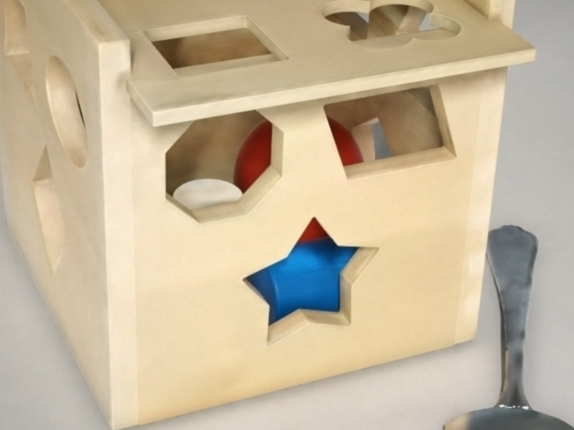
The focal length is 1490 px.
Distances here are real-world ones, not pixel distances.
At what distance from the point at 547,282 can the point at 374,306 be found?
0.322 ft

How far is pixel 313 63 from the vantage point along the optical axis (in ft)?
1.465

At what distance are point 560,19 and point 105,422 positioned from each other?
41.0 cm

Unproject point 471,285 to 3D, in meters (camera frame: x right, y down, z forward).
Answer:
(0.066, 0.026, 0.535)

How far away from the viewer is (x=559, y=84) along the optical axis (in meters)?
0.740

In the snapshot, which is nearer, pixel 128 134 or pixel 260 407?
pixel 128 134

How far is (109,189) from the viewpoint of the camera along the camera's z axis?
45.1cm

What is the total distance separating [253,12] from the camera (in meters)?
0.477

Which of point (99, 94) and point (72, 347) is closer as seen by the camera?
point (99, 94)

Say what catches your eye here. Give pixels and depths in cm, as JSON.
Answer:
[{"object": "wooden shape sorter box", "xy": [248, 35], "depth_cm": 59.8}]

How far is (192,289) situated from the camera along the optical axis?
0.483 m

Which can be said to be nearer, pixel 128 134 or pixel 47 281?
pixel 128 134

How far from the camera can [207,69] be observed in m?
0.451

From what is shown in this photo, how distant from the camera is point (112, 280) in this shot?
1.537ft

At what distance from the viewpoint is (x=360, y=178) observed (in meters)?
0.489

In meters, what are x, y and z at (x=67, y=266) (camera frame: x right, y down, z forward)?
(-0.075, 0.018, 0.517)

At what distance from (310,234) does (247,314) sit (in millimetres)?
69

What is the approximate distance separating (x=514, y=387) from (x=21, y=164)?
0.198 metres
